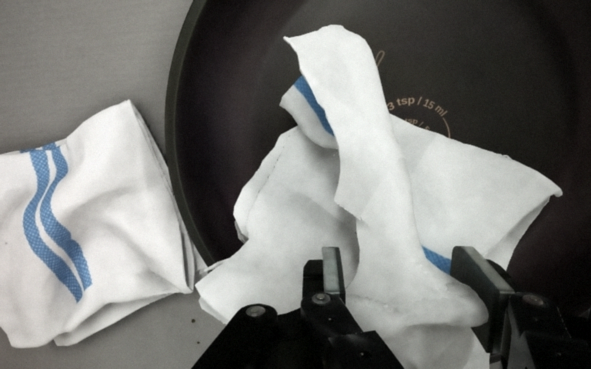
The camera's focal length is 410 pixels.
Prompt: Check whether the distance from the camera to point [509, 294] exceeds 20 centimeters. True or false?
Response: False.

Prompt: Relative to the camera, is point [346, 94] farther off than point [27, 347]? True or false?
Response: False.

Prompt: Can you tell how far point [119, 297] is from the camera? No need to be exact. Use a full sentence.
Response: The camera sees point [119, 297] at a depth of 30 centimeters.

